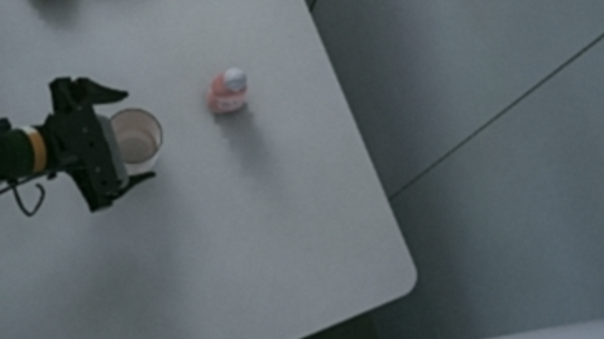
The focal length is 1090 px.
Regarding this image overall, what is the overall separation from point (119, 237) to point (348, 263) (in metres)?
0.30

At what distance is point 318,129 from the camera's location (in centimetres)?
148.7

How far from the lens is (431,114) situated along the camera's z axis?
150.8 cm

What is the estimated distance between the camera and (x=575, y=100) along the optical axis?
3.531ft

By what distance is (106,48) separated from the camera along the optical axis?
1465 millimetres

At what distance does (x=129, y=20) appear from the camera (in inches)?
58.15

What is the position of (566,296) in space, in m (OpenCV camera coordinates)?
(0.308, 0.149, 1.255)

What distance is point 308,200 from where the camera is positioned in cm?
146.5

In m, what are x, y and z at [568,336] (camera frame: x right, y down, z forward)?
(0.281, 0.177, 1.138)

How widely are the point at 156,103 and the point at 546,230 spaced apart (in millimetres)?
543

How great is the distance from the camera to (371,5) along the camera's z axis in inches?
65.71

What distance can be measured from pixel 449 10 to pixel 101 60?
18.18 inches

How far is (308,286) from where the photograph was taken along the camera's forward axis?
4.733 ft

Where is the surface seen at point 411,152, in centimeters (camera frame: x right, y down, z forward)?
(16.4, -2.5, 163.6)

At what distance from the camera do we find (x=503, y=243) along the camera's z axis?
1.39 m
